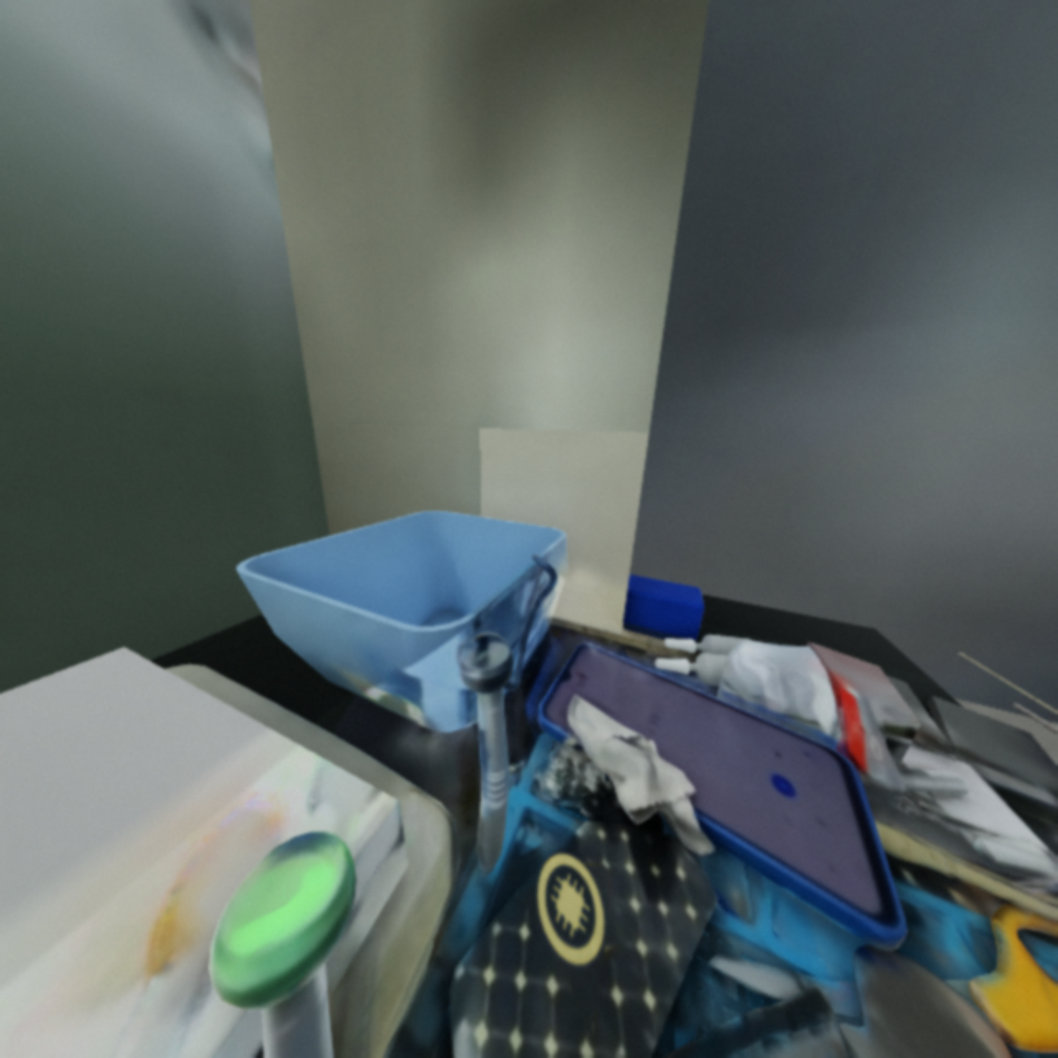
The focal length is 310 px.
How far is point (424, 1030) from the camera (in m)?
0.10
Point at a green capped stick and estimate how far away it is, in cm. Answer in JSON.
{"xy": [290, 895], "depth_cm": 4.6}
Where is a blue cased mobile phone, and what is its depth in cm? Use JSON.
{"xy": [739, 799], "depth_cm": 14.9}
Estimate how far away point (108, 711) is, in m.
0.11
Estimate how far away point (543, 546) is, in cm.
26.7
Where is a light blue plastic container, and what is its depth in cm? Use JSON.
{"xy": [410, 590], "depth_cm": 29.1}
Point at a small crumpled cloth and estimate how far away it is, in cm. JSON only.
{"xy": [650, 789], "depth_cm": 14.6}
